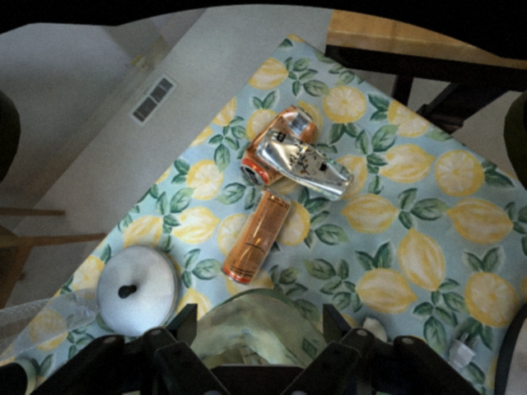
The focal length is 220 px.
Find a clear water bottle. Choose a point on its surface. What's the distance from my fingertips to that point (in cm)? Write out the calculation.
Where the fingertips would meet: pixel (260, 310), depth ≈ 16.3 cm
Clear water bottle: pixel (62, 313), depth ≈ 34.3 cm
Forward = object depth - fingertip depth = 34.3 - 16.3 = 18.0 cm
Right of the fingertips ≈ -30.6 cm
Down from the fingertips ≈ 9.5 cm
Total distance = √(forward² + right² + down²) = √(18.0² + (-30.6)² + 9.5²) = 36.8 cm
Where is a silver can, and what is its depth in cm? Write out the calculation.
Position in the image: (315, 177)
Edges: (261, 140), (349, 188)
Apparent size = √((349 - 261)² + (188 - 140)²) = 100 px
True size ≈ 15.1 cm
Distance = focal length · true size / apparent size = 220 · 15.1 / 100 = 33.2 cm
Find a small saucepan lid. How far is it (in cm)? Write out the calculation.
Position in the image: (148, 301)
Edges: (98, 309), (175, 269)
Apparent size = √((175 - 98)² + (309 - 269)²) = 87 px
True size ≈ 15.3 cm
Distance = focal length · true size / apparent size = 220 · 15.3 / 87 = 38.7 cm
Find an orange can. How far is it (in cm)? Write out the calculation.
Position in the image: (258, 228)
Edges: (233, 281), (279, 193)
Apparent size = √((279 - 233)² + (281 - 193)²) = 99 px
True size ≈ 15.1 cm
Distance = focal length · true size / apparent size = 220 · 15.1 / 99 = 33.6 cm
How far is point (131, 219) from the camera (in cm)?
43.4
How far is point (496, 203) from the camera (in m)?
0.36
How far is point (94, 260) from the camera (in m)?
0.43
